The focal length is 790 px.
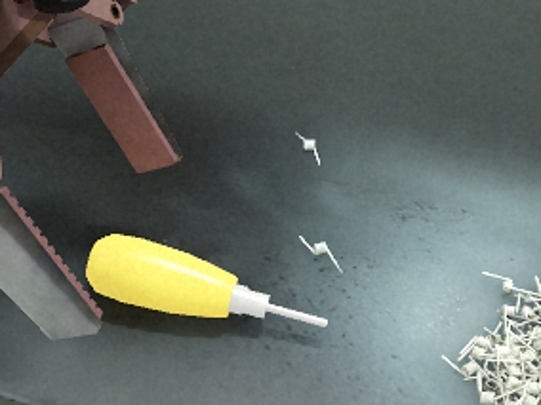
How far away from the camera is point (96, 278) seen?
0.302 m

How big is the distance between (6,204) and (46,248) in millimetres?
20

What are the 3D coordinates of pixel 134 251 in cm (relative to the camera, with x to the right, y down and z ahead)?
(-5.2, 1.9, 30.2)

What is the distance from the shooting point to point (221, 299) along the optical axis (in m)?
0.301

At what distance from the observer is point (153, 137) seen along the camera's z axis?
0.312 meters

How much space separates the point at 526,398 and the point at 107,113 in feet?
0.622

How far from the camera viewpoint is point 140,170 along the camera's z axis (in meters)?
0.325

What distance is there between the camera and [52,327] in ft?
0.842

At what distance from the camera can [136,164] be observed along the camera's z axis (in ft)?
1.060

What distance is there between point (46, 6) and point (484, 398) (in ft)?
0.672

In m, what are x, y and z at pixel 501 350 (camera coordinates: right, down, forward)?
(0.089, 0.057, 0.309)

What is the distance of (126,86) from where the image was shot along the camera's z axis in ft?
0.977

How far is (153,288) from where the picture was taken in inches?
11.78

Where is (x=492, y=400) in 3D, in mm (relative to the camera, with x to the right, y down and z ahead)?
(81, 73, 295)

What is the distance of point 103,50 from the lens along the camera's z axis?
28.9 cm

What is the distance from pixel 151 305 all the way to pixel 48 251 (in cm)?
7.2
